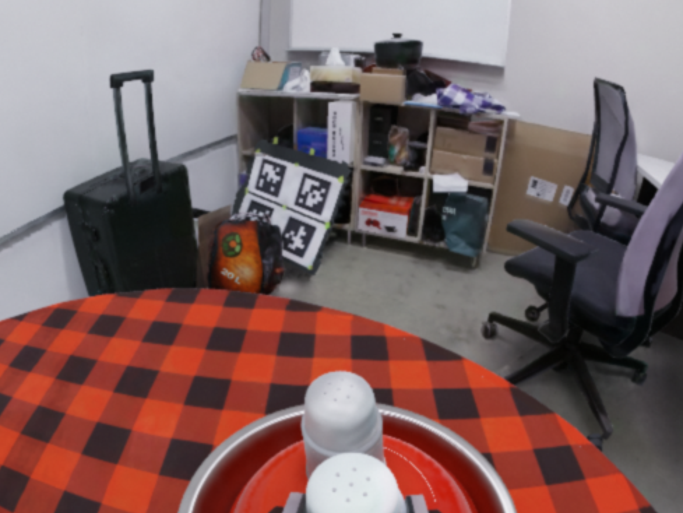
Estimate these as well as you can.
- more distant: the white shaker at 361,484 or the spot at 226,383: the spot at 226,383
- Distance (the white shaker at 361,484, the spot at 345,352): 32 cm
- the spot at 157,28 camera distance: 140 cm
- distant one of the spot at 45,315, the spot at 81,84: the spot at 81,84
